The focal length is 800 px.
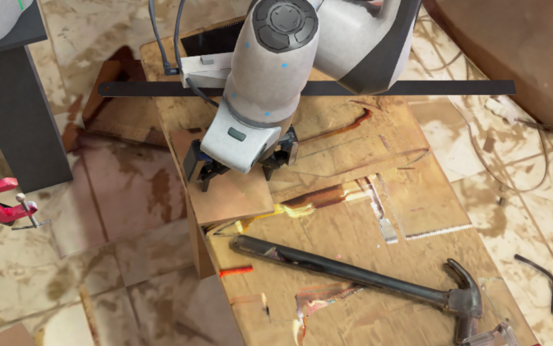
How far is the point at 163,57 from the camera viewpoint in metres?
0.966

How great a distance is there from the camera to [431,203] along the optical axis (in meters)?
1.125

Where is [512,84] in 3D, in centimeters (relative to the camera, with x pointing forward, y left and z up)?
(122.2, -35.8, 13.4)

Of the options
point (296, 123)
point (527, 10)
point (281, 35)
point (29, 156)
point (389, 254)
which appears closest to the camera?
point (281, 35)

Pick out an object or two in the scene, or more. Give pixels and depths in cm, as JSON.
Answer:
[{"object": "red clamp", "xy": [12, 214], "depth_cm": 90.5}, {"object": "black hex key", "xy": [535, 265], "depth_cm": 172.5}, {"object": "long metal ruler", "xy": [498, 89], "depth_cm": 121.7}]

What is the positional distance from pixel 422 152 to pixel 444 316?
9.66 inches

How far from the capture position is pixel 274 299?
1.048m

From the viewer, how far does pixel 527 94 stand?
1.880 metres

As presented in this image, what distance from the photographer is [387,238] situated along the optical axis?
1.097m

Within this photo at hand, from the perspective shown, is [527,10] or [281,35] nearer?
[281,35]

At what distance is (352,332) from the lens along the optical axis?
3.393ft

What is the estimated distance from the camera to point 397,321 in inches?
41.12

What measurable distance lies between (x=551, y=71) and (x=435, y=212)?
87.4 centimetres

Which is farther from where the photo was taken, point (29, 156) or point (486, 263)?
point (29, 156)

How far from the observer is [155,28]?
0.946 metres

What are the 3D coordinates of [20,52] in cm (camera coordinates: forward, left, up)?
(132.1, 42.4, 20.0)

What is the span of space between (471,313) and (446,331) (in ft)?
0.135

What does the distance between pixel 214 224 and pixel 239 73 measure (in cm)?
29.2
